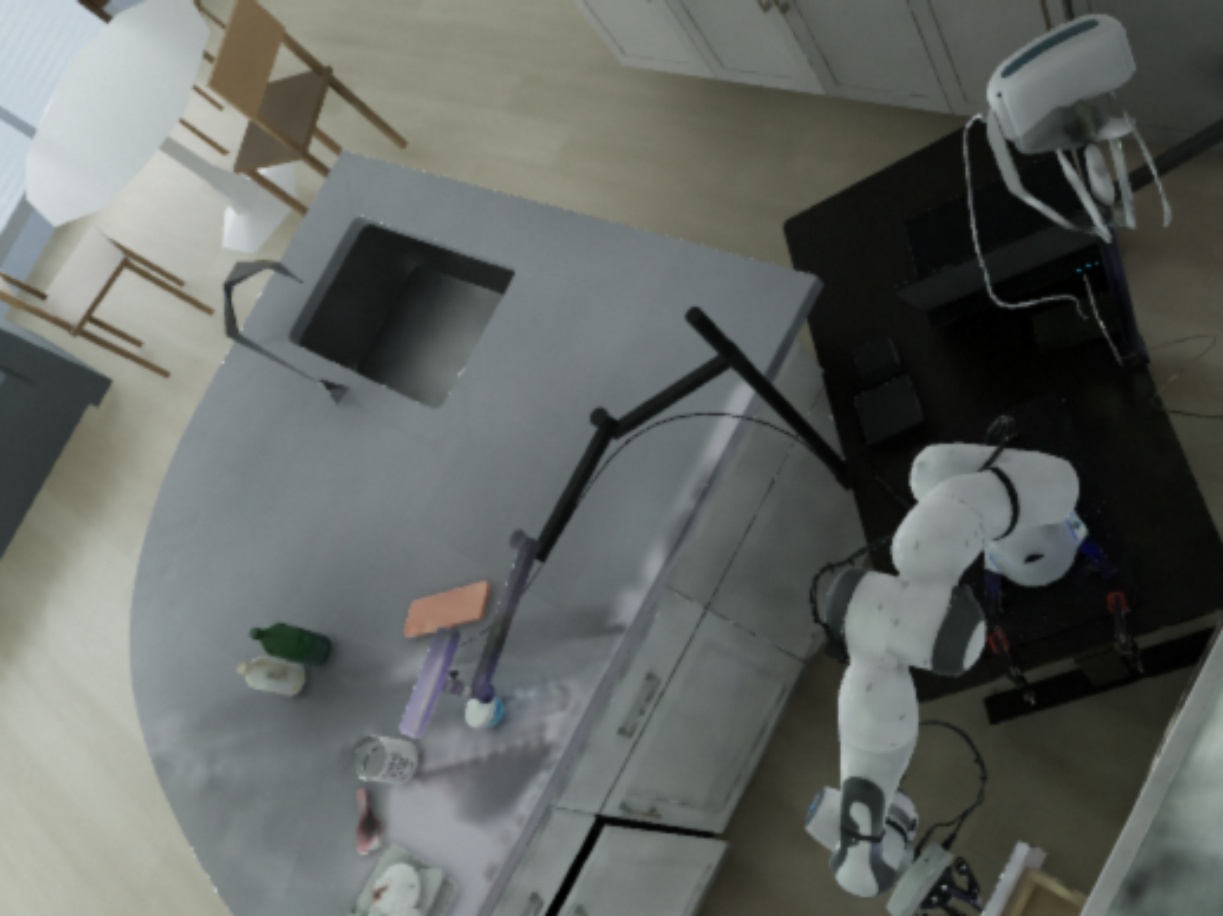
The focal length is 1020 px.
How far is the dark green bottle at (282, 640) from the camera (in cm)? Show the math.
Physical span ≈ 19.1 cm
Opposite edges: (250, 632), (330, 653)
Apparent span = √((330 − 250)² + (653 − 632)²) = 83 px
Distance = focal length × physical span / apparent span = 1020 × 19.1 / 83 = 234.7 cm
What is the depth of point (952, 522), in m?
1.348
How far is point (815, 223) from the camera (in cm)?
235.3
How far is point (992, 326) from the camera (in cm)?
206.0
